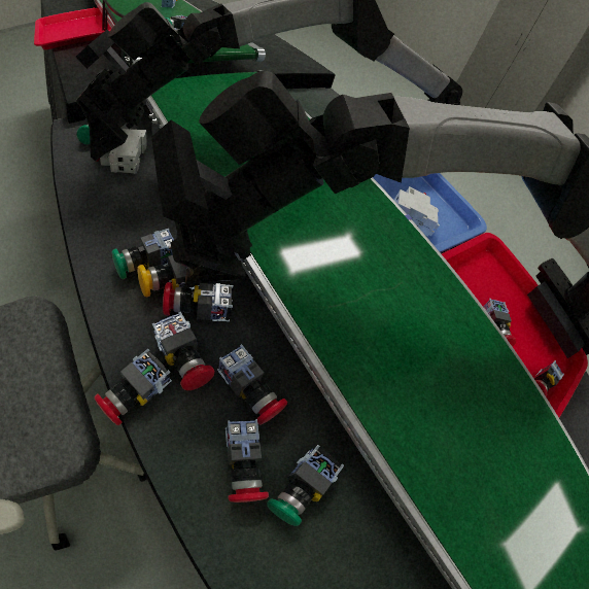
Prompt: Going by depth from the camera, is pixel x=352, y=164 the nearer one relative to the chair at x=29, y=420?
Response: yes

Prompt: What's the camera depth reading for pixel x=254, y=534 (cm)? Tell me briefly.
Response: The range from the camera to pixel x=254, y=534 is 31.2 centimetres.

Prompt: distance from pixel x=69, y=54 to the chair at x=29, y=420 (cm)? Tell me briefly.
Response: Pixel x=69, y=54 and the chair at x=29, y=420 sit about 85.7 centimetres from each other.

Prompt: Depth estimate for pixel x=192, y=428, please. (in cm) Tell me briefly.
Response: In camera coordinates, pixel x=192, y=428 has a depth of 35.7 centimetres.

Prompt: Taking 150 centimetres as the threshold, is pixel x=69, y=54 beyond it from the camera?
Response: no

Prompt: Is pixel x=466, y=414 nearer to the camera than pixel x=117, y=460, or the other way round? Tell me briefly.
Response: Comparing how far pixel x=117, y=460 and pixel x=466, y=414 are from the camera, the nearer is pixel x=466, y=414.

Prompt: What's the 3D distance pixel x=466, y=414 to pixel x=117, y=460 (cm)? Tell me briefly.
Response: Pixel x=466, y=414 and pixel x=117, y=460 sit about 87.8 centimetres from each other.

